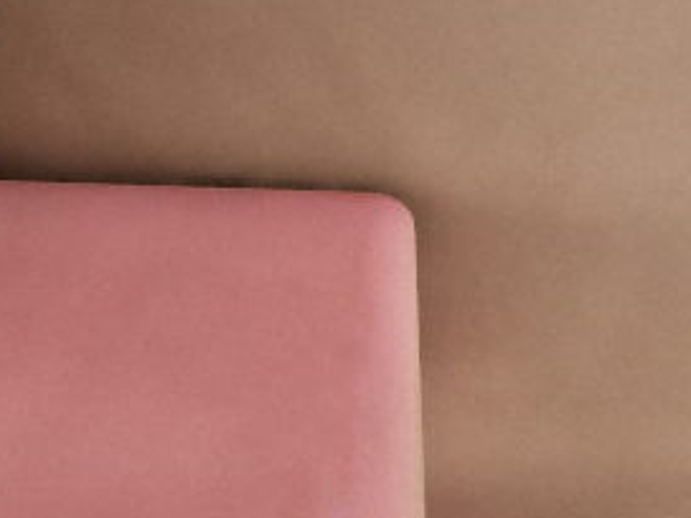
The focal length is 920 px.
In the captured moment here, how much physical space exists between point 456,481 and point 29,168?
0.454 ft

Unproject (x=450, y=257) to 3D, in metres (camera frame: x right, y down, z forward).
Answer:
(0.023, 0.000, 0.201)

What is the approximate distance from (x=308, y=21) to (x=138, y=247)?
0.173 feet

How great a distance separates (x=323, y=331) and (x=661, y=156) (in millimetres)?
76

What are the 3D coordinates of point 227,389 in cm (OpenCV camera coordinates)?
(-1.8, 2.0, 14.5)

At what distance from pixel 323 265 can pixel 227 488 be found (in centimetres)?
5.2

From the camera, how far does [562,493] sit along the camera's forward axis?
253 millimetres

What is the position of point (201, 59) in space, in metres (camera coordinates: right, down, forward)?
(-0.027, -0.037, 0.177)

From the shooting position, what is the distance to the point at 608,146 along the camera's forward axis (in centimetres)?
17.6

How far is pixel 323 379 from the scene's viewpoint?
14.5 centimetres

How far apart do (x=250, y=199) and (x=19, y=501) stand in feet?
0.257

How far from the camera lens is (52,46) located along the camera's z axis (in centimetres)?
18.0

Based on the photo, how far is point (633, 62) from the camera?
6.44 inches

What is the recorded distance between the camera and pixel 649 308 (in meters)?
0.202

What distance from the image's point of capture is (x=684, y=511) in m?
0.251

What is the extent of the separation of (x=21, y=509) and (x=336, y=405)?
0.046 metres

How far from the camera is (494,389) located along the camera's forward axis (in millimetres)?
228

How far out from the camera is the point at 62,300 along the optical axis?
0.166 metres
